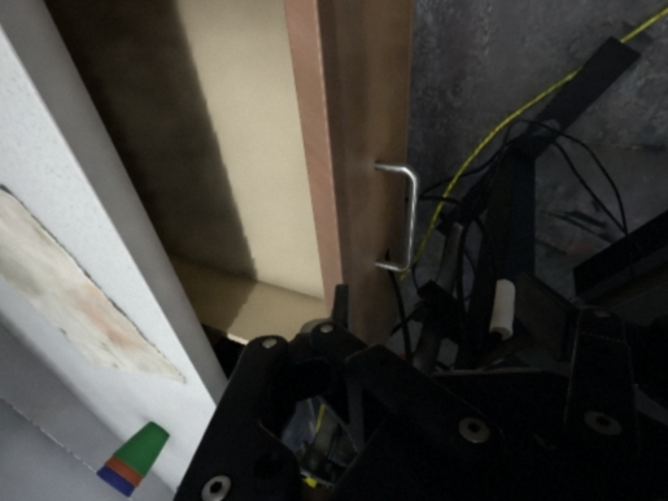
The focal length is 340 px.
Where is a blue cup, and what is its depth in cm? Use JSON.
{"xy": [126, 489], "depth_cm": 61.2}
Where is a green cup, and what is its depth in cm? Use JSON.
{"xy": [149, 440], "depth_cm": 66.3}
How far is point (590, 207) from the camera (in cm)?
93.9
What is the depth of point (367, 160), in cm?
25.1
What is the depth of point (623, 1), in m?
0.69
